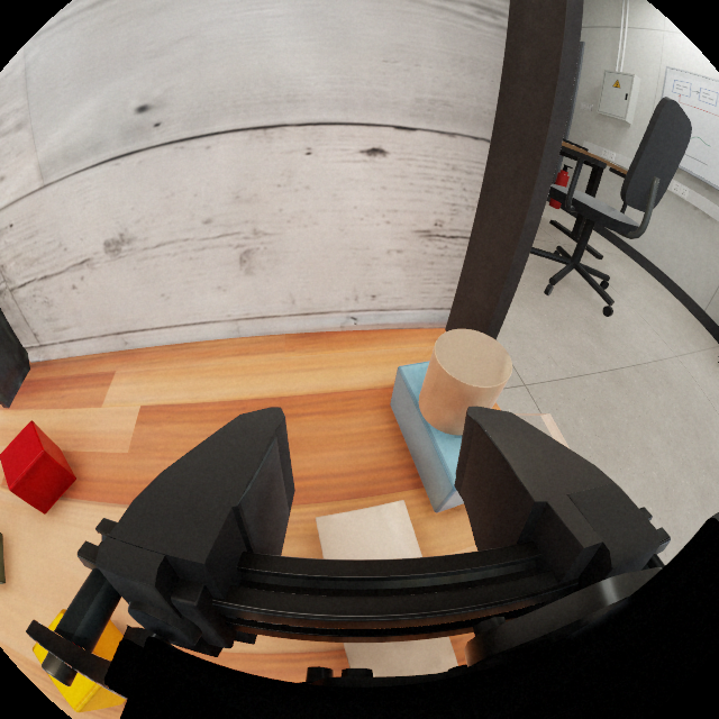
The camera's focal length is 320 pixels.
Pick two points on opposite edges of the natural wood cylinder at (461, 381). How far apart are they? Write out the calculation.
Physical size: about 3.9 cm
Endpoints: (438, 429), (485, 334)
Size in pixels = sqrt((485 - 438)^2 + (429 - 334)^2) = 106 px
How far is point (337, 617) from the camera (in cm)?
2.9
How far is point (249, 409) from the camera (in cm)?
15.3
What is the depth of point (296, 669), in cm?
7.2
